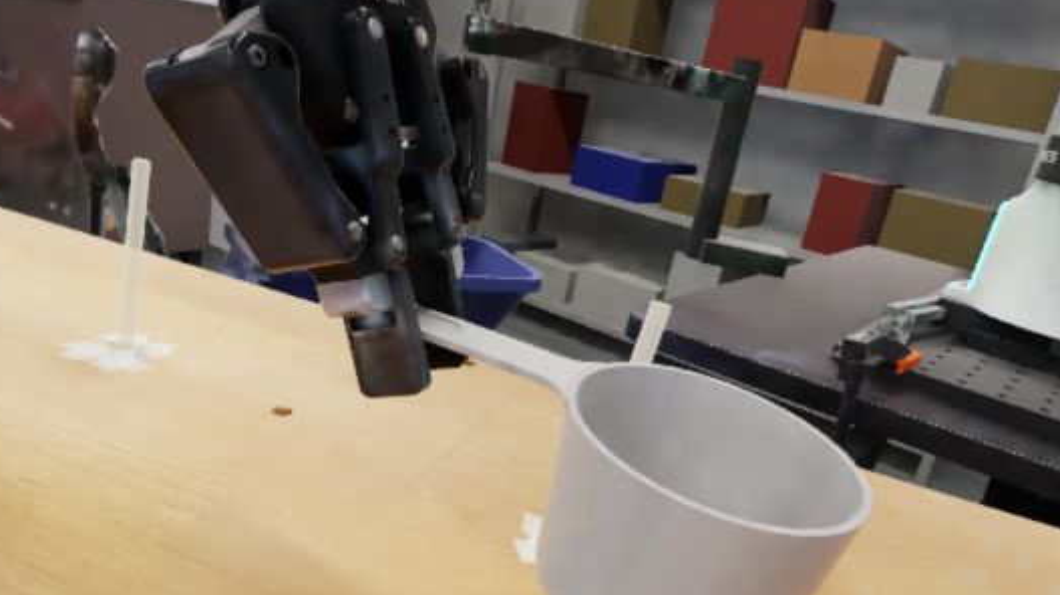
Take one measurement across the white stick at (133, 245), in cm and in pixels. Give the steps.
Physical size ≈ 9.7 cm
Opposite edges: (124, 349), (141, 158)
Size in pixels = √((141 − 124)² + (349 − 158)²) = 192 px
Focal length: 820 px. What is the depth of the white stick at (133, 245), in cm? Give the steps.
Distance from the camera = focal length × physical size ÷ size in pixels = 820 × 9.7 ÷ 192 = 41.4 cm
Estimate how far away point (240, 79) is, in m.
0.176
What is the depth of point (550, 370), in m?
0.234
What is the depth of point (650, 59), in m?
0.726
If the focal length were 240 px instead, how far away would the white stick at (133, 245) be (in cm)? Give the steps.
Distance from the camera = focal length × physical size ÷ size in pixels = 240 × 9.7 ÷ 192 = 12.1 cm
